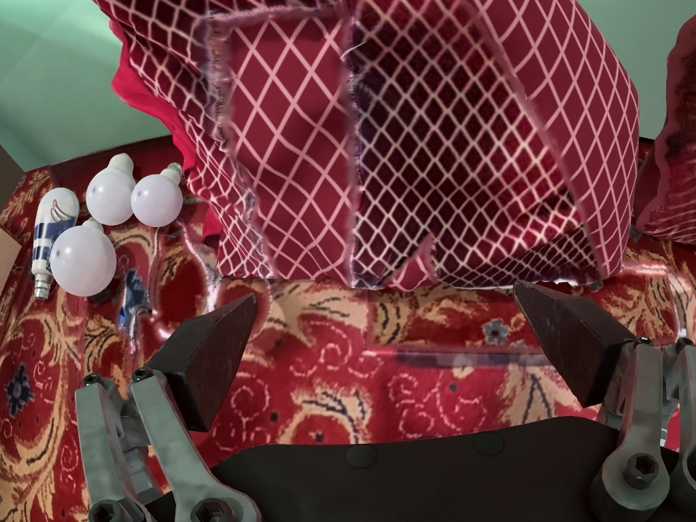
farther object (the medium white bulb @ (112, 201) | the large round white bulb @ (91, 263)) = medium white bulb
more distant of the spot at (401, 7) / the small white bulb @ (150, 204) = small white bulb @ (150, 204)
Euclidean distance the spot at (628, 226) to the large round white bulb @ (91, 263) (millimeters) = 517
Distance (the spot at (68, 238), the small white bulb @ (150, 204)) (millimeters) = 99
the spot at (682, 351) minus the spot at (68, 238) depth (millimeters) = -231
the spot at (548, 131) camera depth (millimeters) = 187
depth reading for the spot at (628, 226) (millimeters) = 240
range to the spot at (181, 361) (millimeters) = 75
